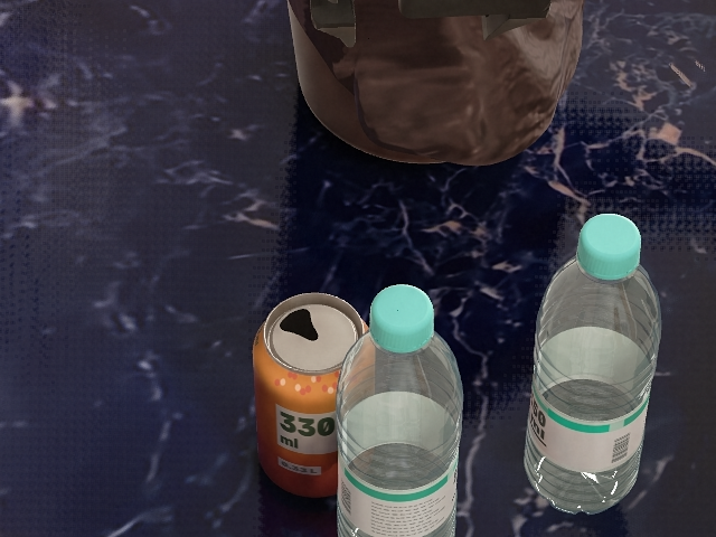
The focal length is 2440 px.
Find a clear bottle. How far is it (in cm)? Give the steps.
Position in the image: (610, 344)
Endpoints: (532, 376), (649, 395)
Size in pixels = sqrt((649 - 532)^2 + (395 - 376)^2) = 119 px
Actual size: about 6.3 cm
Depth = focal length * actual size / size in pixels = 2440 * 6.3 / 119 = 129.2 cm
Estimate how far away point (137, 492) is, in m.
1.379
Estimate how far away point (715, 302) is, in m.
1.465
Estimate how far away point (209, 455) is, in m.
1.395
